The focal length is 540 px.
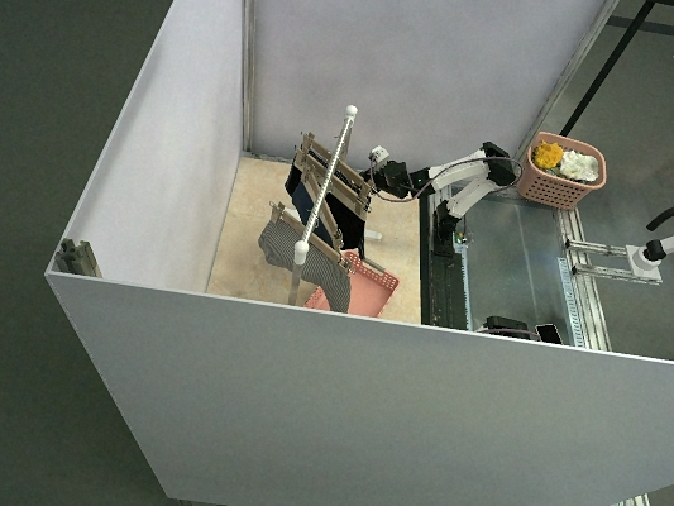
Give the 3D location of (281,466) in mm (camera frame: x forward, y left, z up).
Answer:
(1186, 124, -472)

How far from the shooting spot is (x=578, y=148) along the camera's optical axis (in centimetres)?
213.4

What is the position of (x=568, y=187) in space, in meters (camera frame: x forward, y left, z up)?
(2.024, -0.859, 0.242)

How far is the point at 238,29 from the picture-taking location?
1.600 m

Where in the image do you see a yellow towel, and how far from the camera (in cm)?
(544, 154), 201.1 cm

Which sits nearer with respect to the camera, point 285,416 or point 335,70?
point 285,416

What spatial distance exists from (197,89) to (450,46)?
891 mm

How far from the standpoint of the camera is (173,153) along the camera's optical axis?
106.2cm

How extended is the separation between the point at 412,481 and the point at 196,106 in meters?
0.964

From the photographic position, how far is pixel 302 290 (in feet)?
5.761

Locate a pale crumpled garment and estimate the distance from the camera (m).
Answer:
(578, 167), 2.022 m

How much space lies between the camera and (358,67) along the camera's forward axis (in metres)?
1.789

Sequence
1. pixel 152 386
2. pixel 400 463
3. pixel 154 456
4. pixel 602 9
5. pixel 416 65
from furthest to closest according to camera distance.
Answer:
pixel 416 65 > pixel 602 9 > pixel 154 456 > pixel 400 463 > pixel 152 386

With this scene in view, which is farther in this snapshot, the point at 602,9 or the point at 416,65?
the point at 416,65

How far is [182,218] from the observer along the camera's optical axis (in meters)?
1.229

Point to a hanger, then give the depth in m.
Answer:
(344, 268), 1.268 m

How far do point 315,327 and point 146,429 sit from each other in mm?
597

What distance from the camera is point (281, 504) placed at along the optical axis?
1537 mm

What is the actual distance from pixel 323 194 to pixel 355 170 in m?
0.899

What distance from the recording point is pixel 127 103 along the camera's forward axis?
76.2cm

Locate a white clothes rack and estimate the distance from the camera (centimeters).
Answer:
[297, 270], 123.5 centimeters
